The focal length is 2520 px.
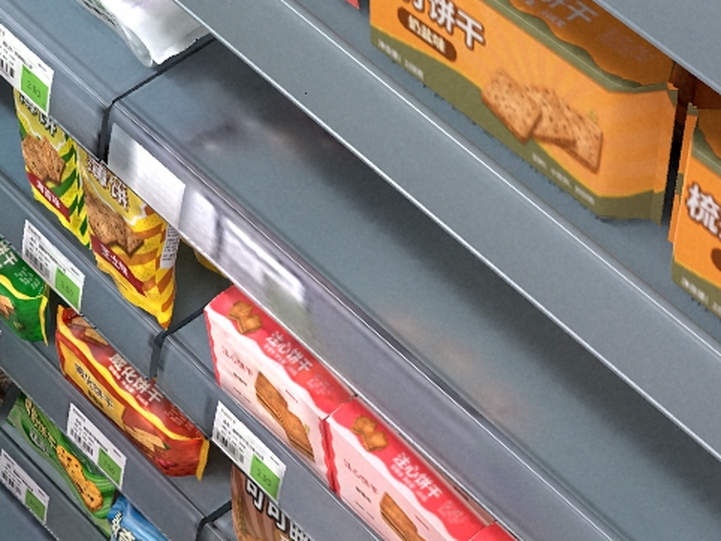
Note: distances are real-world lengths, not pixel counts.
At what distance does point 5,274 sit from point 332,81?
885mm

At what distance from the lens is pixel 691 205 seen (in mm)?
1195

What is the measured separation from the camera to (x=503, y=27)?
1253mm

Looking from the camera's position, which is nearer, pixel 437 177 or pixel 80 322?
pixel 437 177

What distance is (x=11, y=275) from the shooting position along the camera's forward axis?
2202 mm

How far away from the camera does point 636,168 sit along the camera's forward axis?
4.087 feet

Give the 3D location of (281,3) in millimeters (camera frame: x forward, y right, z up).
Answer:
(1393, -43, 147)

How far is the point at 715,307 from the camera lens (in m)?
1.218

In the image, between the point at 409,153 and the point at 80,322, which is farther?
the point at 80,322

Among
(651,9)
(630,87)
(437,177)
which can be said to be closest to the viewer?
(651,9)

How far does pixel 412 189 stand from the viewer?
4.432ft

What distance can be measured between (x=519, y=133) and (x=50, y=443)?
1.221 meters

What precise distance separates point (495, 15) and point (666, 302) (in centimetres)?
16.6

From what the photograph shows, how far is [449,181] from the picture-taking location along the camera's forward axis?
1.324 m

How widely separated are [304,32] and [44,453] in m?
1.143

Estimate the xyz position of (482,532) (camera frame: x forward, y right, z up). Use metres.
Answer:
(1.649, 0.080, -0.172)

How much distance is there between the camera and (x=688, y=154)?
118.9 centimetres
